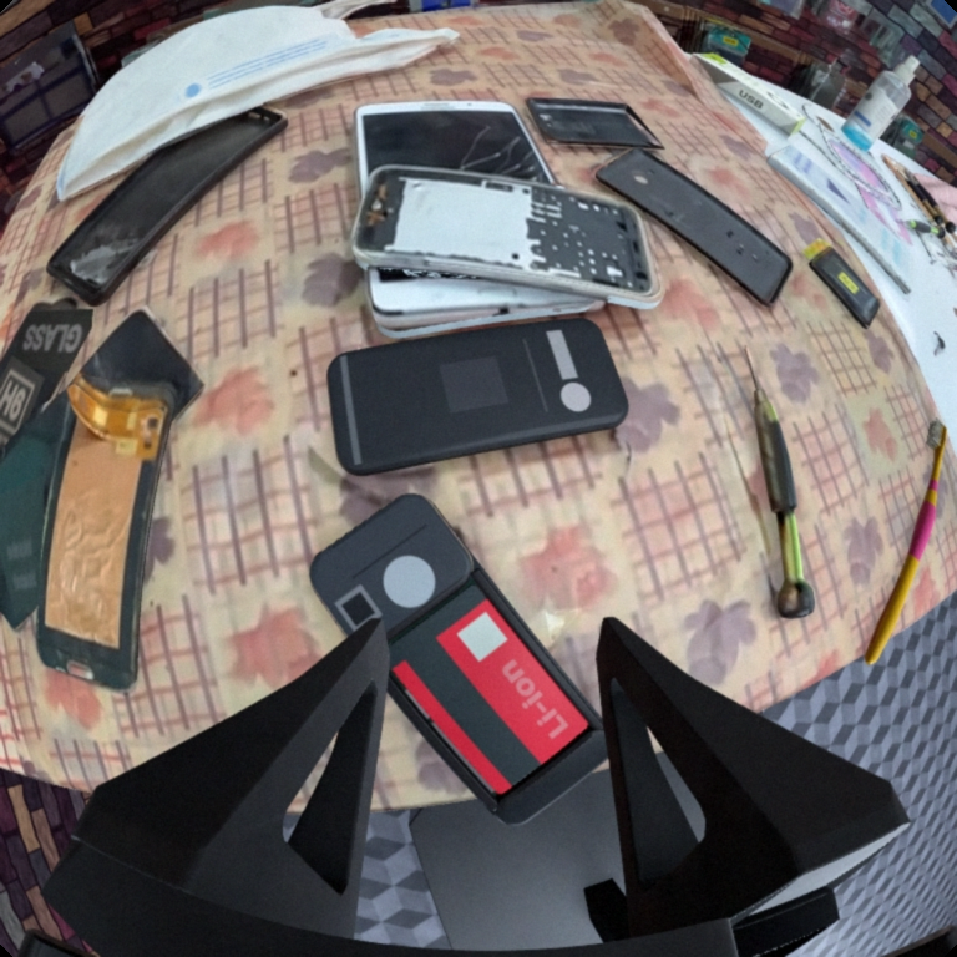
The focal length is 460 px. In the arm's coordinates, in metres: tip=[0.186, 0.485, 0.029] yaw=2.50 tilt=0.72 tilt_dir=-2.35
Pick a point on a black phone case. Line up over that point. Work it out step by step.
Black phone case: pixel (145, 193)
Going straight down, the gripper lands at: (477, 631)
Error right in the picture ≈ -0.217 m
Error up in the picture ≈ 0.242 m
Picture right, in the arm's axes = (cos(yaw), sin(yaw)) = (cos(2.50), sin(2.50)) = (-0.801, 0.598)
Picture up, in the arm's axes = (-sin(yaw), cos(yaw)) = (-0.598, -0.801)
Move = error right × picture right + error up × picture up = -0.217 × (-0.801, 0.598) + 0.242 × (-0.598, -0.801) = (0.029, -0.324) m
Goal = tip + move = (0.186, 0.485) + (0.029, -0.324) = (0.215, 0.161) m
Distance to move = √(0.029² + (-0.324)²) = 0.325 m
Lined up already (within 0.02 m)? 0.325 ≥ 0.02, so no
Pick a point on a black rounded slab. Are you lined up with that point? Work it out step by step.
Black rounded slab: pixel (370, 413)
Going straight down, the gripper lands at: (477, 631)
Error right in the picture ≈ -0.039 m
Error up in the picture ≈ 0.078 m
Picture right, in the arm's axes = (cos(yaw), sin(yaw)) = (cos(2.50), sin(2.50)) = (-0.801, 0.598)
Picture up, in the arm's axes = (-sin(yaw), cos(yaw)) = (-0.598, -0.801)
Move = error right × picture right + error up × picture up = -0.039 × (-0.801, 0.598) + 0.078 × (-0.598, -0.801) = (-0.015, -0.086) m
Goal = tip + move = (0.186, 0.485) + (-0.015, -0.086) = (0.171, 0.399) m
Distance to move = √((-0.015)² + (-0.086)²) = 0.087 m
Lined up (within 0.02 m)? 0.087 ≥ 0.02, so no
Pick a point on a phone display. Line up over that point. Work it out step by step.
Phone display: pixel (114, 420)
Going straight down, the gripper lands at: (477, 631)
Error right in the picture ≈ -0.160 m
Error up in the picture ≈ 0.076 m
Picture right, in the arm's axes = (cos(yaw), sin(yaw)) = (cos(2.50), sin(2.50)) = (-0.801, 0.598)
Picture up, in the arm's axes = (-sin(yaw), cos(yaw)) = (-0.598, -0.801)
Move = error right × picture right + error up × picture up = -0.160 × (-0.801, 0.598) + 0.076 × (-0.598, -0.801) = (0.083, -0.157) m
Goal = tip + move = (0.186, 0.485) + (0.083, -0.157) = (0.269, 0.328) m
Distance to move = √(0.083² + (-0.157)²) = 0.178 m
Lined up already (within 0.02 m)? 0.178 ≥ 0.02, so no
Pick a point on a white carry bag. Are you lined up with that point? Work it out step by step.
White carry bag: pixel (242, 76)
Going straight down, the gripper lands at: (477, 631)
Error right in the picture ≈ -0.178 m
Error up in the picture ≈ 0.357 m
Picture right, in the arm's axes = (cos(yaw), sin(yaw)) = (cos(2.50), sin(2.50)) = (-0.801, 0.598)
Picture up, in the arm's axes = (-sin(yaw), cos(yaw)) = (-0.598, -0.801)
Move = error right × picture right + error up × picture up = -0.178 × (-0.801, 0.598) + 0.357 × (-0.598, -0.801) = (-0.071, -0.392) m
Goal = tip + move = (0.186, 0.485) + (-0.071, -0.392) = (0.115, 0.093) m
Distance to move = √((-0.071)² + (-0.392)²) = 0.398 m
Lined up (within 0.02 m)? 0.398 ≥ 0.02, so no
